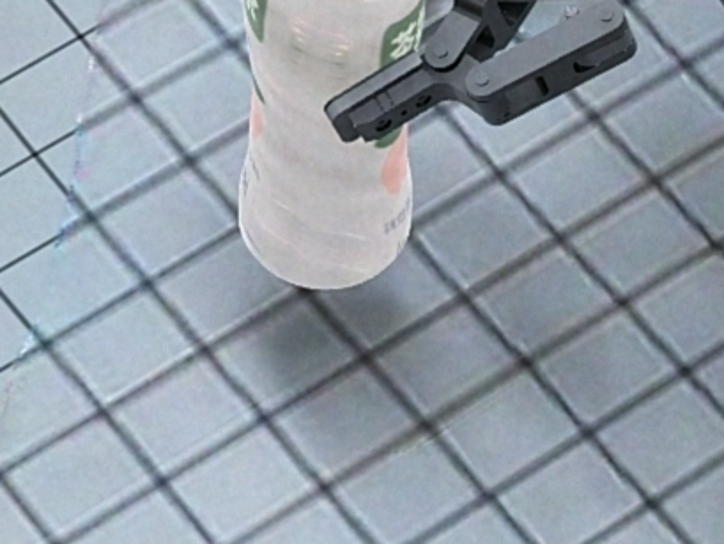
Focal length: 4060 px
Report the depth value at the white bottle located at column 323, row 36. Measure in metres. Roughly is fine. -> 1.4 m
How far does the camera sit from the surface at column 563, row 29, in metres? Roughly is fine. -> 1.4 m
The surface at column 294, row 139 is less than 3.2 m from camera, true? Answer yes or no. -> yes
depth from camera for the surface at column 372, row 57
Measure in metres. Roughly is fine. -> 1.4 m
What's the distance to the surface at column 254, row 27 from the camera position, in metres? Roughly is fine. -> 1.4 m
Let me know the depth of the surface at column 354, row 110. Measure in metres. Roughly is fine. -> 1.4 m
